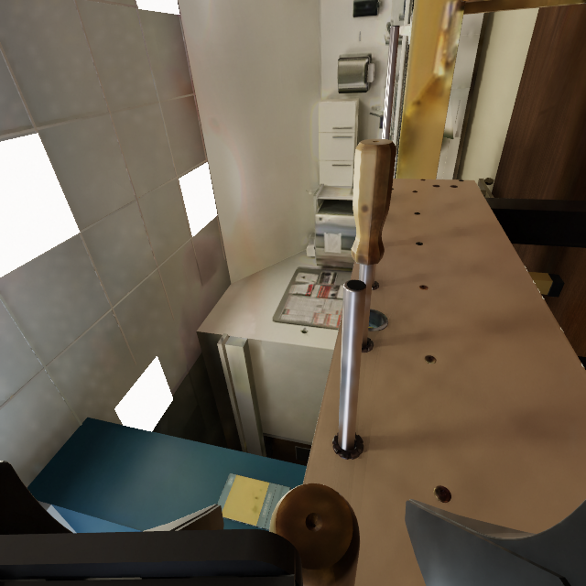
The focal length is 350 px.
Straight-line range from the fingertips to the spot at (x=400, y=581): 7.0 inches.
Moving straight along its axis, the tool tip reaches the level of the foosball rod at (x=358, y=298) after 4.8 inches.
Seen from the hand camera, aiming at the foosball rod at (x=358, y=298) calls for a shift up.
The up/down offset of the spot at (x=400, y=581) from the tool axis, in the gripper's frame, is 5.9 inches down.
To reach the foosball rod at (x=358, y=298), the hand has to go right.
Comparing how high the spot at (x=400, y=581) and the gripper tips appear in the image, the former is lower.
